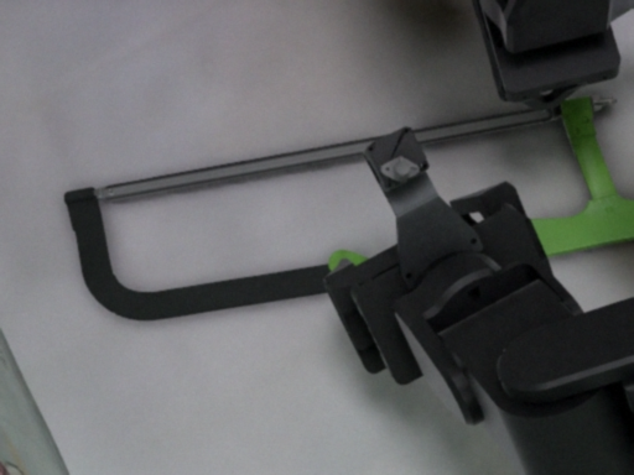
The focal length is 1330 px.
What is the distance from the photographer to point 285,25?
36.66 inches

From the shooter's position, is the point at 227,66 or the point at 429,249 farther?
the point at 227,66

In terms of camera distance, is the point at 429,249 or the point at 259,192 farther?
the point at 259,192

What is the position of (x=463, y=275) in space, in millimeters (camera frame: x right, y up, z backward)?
(75, -19, -678)

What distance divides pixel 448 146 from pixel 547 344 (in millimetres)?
311

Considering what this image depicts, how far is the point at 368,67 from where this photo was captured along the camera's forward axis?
0.91m

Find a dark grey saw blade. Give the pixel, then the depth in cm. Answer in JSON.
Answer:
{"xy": [239, 172], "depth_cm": 88.7}

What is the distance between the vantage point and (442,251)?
2.354 ft

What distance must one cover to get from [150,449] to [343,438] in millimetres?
122

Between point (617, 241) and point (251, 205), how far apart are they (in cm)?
23.8

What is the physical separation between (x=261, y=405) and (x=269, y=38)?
0.26 metres

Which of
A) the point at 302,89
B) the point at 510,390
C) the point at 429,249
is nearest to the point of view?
the point at 510,390

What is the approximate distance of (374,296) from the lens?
2.360 ft

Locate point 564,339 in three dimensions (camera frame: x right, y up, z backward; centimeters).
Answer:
(11.0, -4.5, -59.3)

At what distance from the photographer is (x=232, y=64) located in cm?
92.6

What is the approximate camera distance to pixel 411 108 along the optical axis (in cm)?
89.8

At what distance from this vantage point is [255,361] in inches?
33.50

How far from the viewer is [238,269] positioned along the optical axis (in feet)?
2.87
